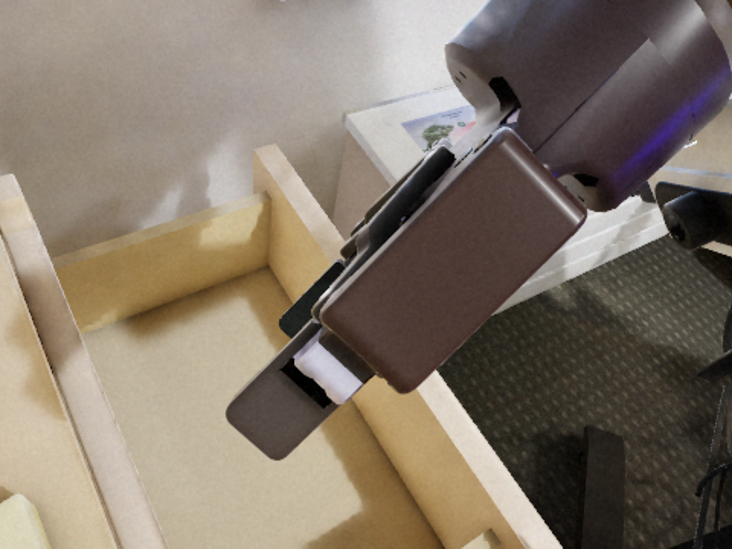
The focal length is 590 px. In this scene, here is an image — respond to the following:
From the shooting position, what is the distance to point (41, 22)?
16.92 inches

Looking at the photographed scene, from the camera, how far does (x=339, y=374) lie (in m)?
0.146

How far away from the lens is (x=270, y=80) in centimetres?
57.1

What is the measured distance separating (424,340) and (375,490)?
0.382 m

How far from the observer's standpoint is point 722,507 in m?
1.109

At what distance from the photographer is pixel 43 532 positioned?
0.257 meters

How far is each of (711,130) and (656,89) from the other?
0.053 metres

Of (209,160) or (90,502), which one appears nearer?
(90,502)

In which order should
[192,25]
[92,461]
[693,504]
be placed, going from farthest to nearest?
[693,504], [192,25], [92,461]

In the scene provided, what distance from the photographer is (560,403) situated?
3.891 ft

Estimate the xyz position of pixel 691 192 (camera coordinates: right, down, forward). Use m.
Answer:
(0.124, -0.031, 0.224)

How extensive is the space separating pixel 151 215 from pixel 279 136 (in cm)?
15.8

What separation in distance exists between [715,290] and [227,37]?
1.368 meters

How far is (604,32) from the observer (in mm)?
150

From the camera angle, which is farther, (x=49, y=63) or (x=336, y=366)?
(x=49, y=63)

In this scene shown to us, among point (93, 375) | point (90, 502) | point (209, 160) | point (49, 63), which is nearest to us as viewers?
point (90, 502)

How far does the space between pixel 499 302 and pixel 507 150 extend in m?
0.032

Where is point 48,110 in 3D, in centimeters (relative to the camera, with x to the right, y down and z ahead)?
(-25.6, -13.2, 48.3)

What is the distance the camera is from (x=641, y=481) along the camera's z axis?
111.5 cm

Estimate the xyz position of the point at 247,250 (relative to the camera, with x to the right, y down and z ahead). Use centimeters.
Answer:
(-10.9, -2.2, 55.2)

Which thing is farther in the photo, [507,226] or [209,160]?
[209,160]

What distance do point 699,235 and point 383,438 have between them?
0.328 metres

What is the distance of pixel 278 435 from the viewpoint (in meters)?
0.163
